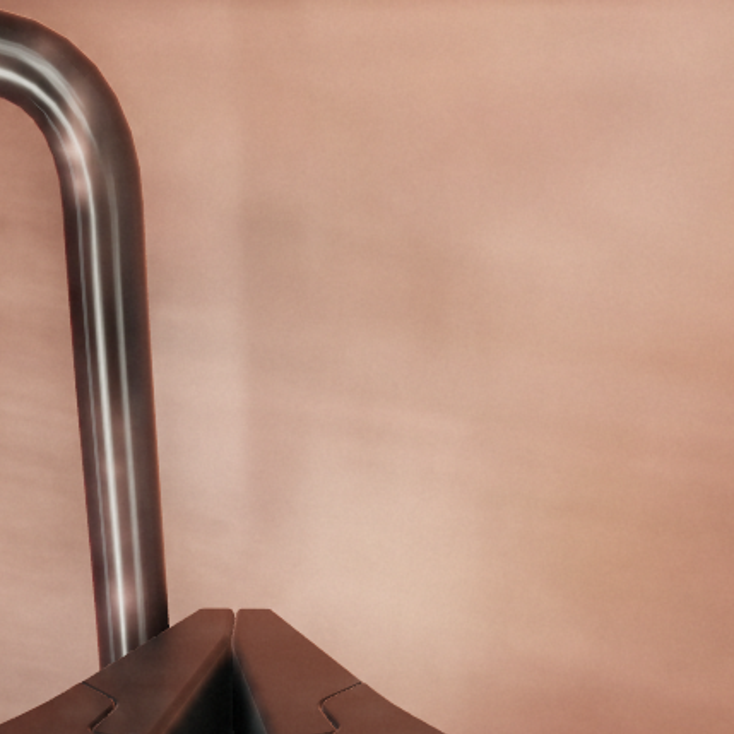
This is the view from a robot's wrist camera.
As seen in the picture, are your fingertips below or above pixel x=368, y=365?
Below

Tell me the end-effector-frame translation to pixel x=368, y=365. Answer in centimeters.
Right 1.6 centimeters; up 2.3 centimeters; forward 2.6 centimeters

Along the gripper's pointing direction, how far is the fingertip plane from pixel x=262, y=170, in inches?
1.1 inches

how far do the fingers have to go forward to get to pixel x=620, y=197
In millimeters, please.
21 millimeters

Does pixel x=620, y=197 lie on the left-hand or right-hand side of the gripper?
Right

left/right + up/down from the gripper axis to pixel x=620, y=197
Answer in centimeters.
Right 4.4 centimeters; up 4.6 centimeters

